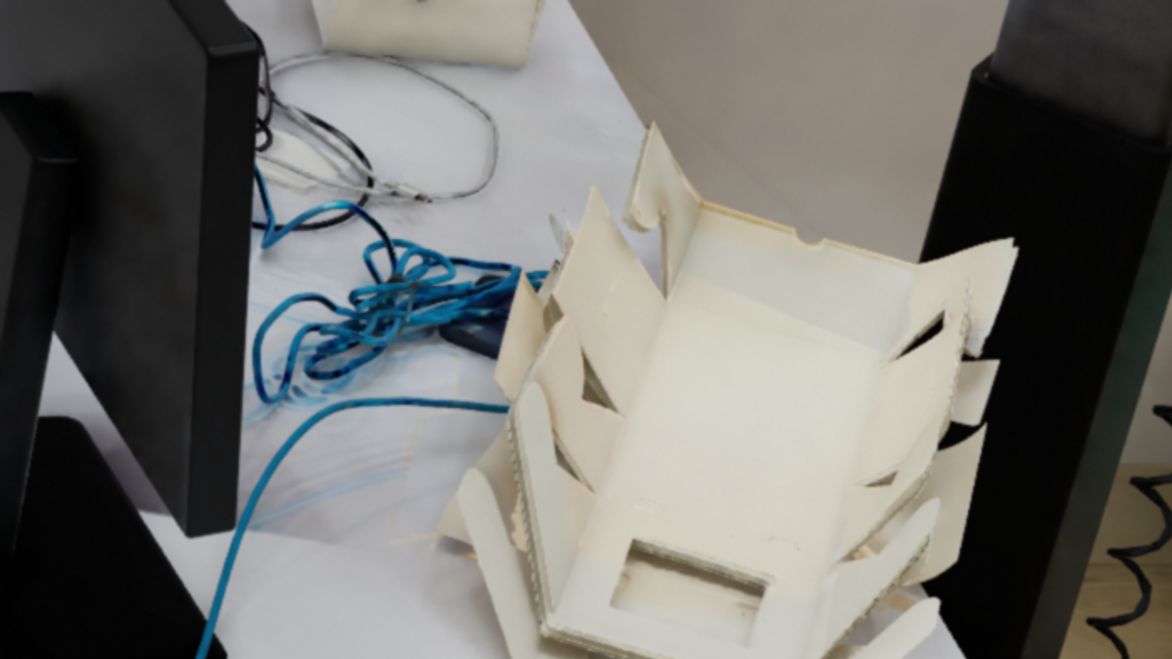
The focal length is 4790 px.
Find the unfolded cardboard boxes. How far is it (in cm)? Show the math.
Location: (728, 380)
Edges: (539, 363), (922, 473)
Size in pixels = sqrt((922 - 539)^2 + (473 - 363)^2) = 398 px
Real size: about 20.8 cm
Distance from the camera = focal length * real size / size in pixels = 4790 * 20.8 / 398 = 250.3 cm
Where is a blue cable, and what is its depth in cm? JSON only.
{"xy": [336, 310], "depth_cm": 256.7}
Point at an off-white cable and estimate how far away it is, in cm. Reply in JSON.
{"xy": [413, 191], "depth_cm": 274.7}
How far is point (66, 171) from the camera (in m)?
2.19
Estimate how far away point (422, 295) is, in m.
2.67
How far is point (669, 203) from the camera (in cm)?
267.2
